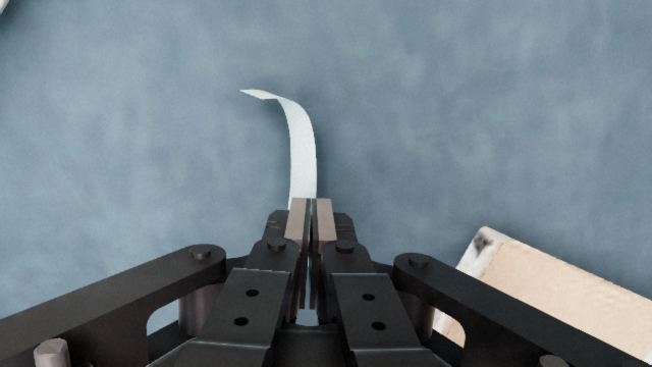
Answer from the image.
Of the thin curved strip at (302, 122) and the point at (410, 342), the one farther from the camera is the thin curved strip at (302, 122).
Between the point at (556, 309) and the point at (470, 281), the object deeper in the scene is the point at (556, 309).
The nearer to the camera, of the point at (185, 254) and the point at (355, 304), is the point at (355, 304).
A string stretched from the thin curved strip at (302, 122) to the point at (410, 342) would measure 9.5 centimetres.
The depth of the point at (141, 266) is 10.1 centimetres.
